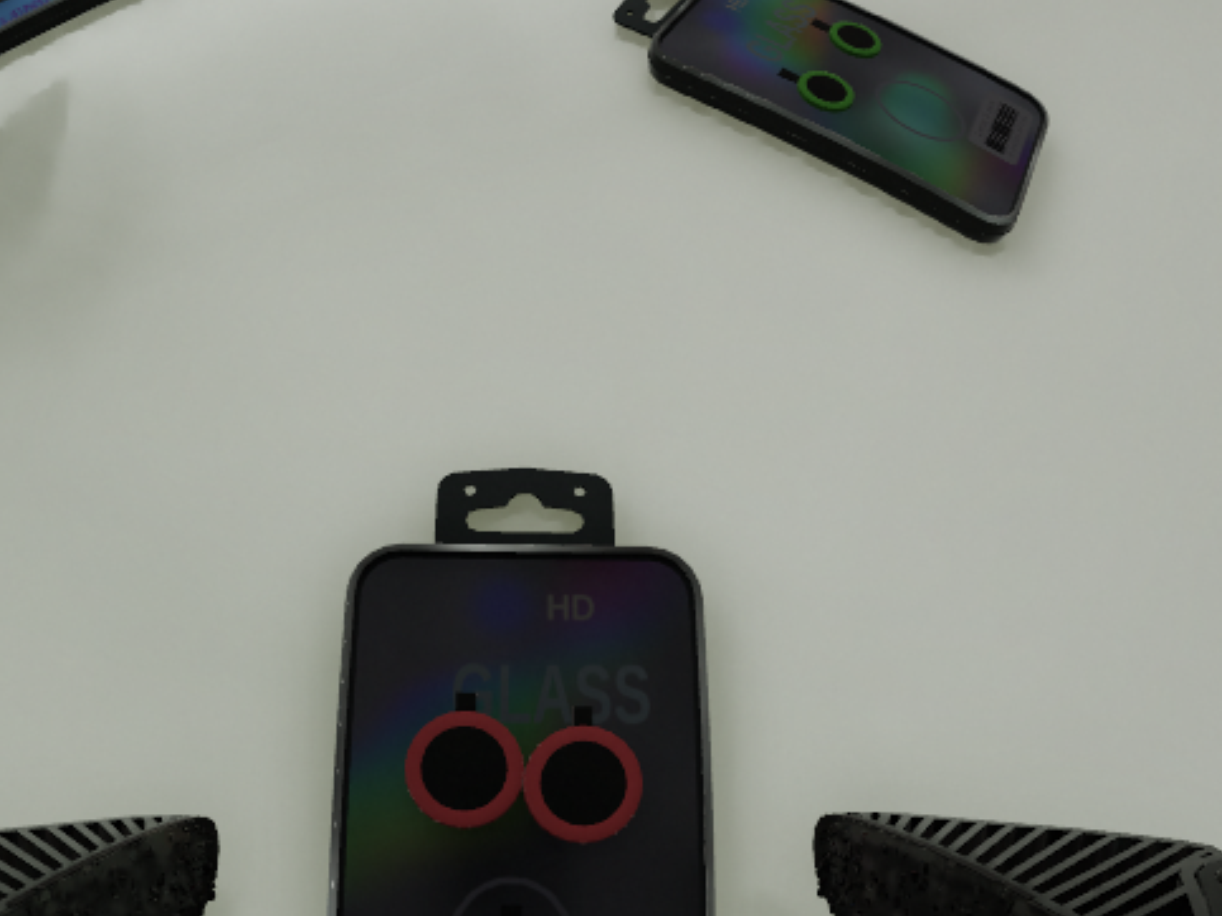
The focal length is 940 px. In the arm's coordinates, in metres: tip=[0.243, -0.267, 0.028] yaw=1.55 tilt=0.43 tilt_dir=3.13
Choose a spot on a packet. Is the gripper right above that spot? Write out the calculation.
Packet: at (497, 694)
Going straight down, the gripper lands at: (515, 836)
Error right in the picture: about -0.002 m
Error up in the picture: about 0.020 m
Picture right, in the arm's axes = (cos(yaw), sin(yaw)) = (cos(1.55), sin(1.55)) = (0.021, 1.000)
Picture up, in the arm's axes = (-sin(yaw), cos(yaw)) = (-1.000, 0.021)
Move = error right * picture right + error up * picture up = -0.002 * (0.021, 1.000) + 0.020 * (-1.000, 0.021) = (-0.020, -0.002) m
Target = tip + move = (0.243, -0.267) + (-0.020, -0.002) = (0.223, -0.269) m
Length of the move = sqrt((-0.020)^2 + (-0.002)^2) = 0.02010 m
Lined up (within 0.02 m)? 0.02010 >= 0.02, so no
